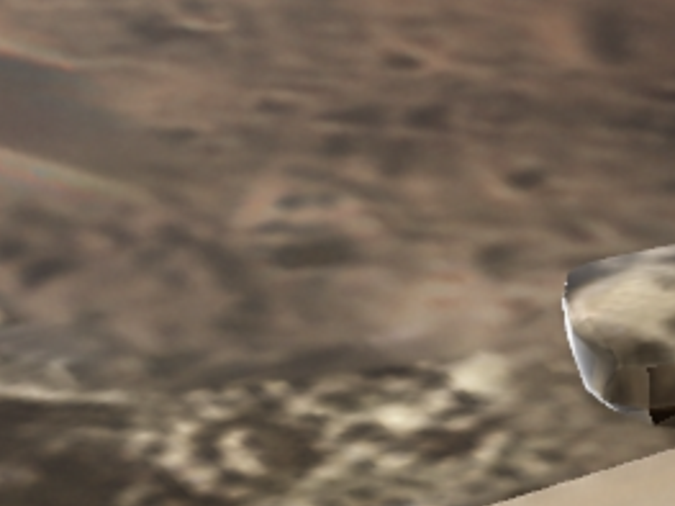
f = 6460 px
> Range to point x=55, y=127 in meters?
approx. 0.867 meters
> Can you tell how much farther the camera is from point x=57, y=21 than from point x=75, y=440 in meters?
approx. 0.119 meters
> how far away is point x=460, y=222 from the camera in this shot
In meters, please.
approx. 0.825 meters
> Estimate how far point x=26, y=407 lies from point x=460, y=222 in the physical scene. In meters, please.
approx. 0.068 meters
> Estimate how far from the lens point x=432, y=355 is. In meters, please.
approx. 0.791 meters
